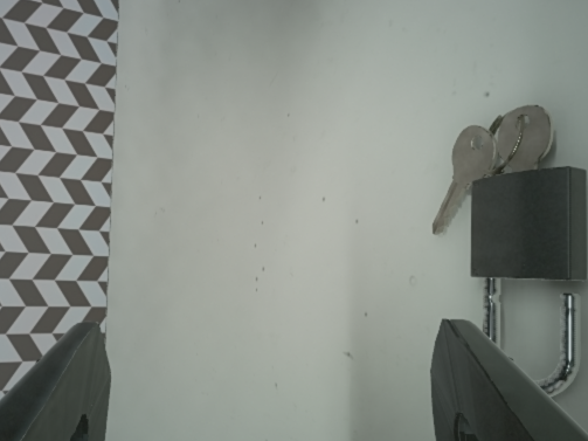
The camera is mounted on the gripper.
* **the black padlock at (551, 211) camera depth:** 6.0 inches
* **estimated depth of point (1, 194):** 21.1 inches
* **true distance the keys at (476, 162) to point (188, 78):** 10.6 inches
